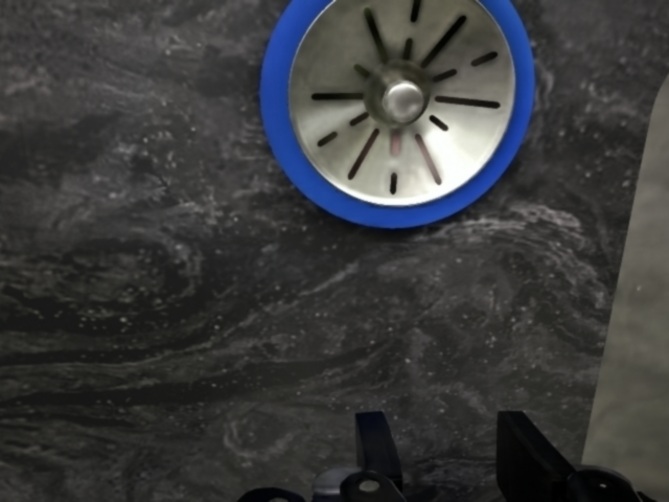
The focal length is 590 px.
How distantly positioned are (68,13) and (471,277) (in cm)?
21.0

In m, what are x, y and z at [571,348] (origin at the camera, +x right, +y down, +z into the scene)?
(0.115, 0.048, 0.290)

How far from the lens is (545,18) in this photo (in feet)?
0.789

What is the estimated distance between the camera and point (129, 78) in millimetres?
247

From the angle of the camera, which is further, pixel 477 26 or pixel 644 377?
pixel 644 377

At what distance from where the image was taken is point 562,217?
268 mm

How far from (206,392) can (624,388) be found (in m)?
0.342

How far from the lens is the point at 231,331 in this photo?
0.286m

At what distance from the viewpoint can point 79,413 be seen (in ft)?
0.991

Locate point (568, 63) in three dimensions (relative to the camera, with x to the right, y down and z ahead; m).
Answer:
(0.096, -0.078, 0.246)

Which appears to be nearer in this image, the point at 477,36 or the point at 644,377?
the point at 477,36

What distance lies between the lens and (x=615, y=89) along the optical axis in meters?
0.250

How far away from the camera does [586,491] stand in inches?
4.52

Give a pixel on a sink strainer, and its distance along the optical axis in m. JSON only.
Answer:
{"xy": [397, 88], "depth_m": 0.216}

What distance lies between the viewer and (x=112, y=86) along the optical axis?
24.8cm

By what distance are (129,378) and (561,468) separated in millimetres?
226

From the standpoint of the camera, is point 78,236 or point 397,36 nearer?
point 397,36

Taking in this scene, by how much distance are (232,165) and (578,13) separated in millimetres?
156
